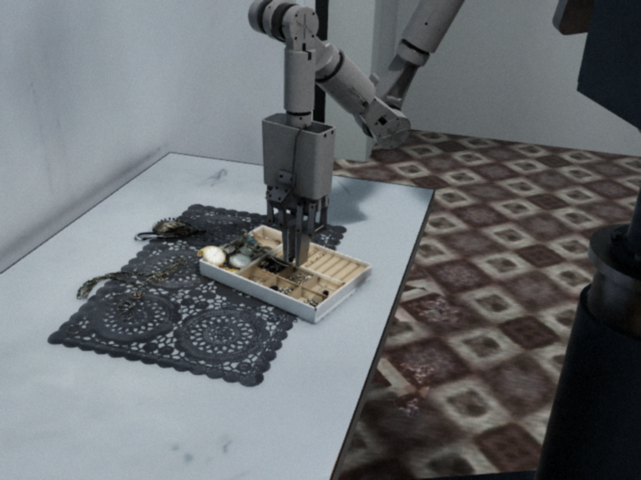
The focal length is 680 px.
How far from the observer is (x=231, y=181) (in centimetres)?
138.3

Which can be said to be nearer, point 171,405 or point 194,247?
point 171,405

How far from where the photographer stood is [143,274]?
104.5 cm

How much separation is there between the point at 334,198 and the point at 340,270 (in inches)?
12.03

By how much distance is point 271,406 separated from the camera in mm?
800

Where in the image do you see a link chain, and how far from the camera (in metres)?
(91,285), 1.014 metres

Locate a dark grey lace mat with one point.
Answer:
(172, 316)

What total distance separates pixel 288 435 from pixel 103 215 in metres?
0.65

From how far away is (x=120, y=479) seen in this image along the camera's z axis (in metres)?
0.70

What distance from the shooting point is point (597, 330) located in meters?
0.81

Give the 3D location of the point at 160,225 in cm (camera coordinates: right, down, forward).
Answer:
(-27.9, -2.5, 118.1)

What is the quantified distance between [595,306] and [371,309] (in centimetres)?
30.7

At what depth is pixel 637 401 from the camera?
31.78 inches

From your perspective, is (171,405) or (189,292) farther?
(189,292)

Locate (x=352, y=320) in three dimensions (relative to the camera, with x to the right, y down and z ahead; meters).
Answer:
(0.046, 0.114, 0.960)

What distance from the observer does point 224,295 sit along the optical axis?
3.296 feet

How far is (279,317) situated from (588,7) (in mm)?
576

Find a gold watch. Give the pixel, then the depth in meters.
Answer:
[212,252], 1.047 meters

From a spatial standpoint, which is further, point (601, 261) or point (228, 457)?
point (601, 261)

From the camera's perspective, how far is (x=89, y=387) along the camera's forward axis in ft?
2.69
